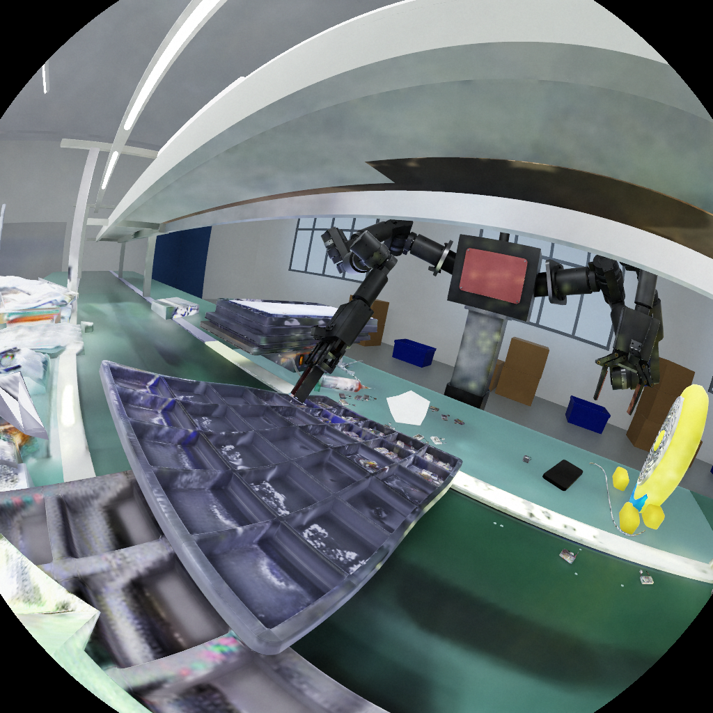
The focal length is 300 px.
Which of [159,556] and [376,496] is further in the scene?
[376,496]

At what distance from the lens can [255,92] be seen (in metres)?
0.180

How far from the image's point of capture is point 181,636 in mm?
110

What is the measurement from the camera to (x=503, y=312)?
3.102ft

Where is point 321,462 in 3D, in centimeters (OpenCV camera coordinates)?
(-4.6, 13.9, 36.9)

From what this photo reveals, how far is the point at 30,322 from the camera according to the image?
708mm

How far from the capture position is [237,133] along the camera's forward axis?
0.222 meters

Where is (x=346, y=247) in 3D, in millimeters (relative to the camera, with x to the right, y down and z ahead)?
(-33, -355, 917)

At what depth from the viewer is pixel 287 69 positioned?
0.503 ft

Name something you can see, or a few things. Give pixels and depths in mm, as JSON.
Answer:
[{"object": "glue syringe", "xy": [328, 381], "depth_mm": 878}, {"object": "dark component tray", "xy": [218, 449], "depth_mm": 304}, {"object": "white paper sheet", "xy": [412, 411], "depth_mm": 839}, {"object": "white bags", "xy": [46, 294], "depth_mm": 801}]

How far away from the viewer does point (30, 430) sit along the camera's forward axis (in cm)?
21.7

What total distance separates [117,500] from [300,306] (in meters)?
0.911

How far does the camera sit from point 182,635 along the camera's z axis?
4.39 inches

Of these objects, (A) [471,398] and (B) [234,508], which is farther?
(A) [471,398]

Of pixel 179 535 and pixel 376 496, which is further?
pixel 376 496

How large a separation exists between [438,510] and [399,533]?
234mm

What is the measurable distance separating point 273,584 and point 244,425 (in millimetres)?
241

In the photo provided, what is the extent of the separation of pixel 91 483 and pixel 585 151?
58.0 centimetres
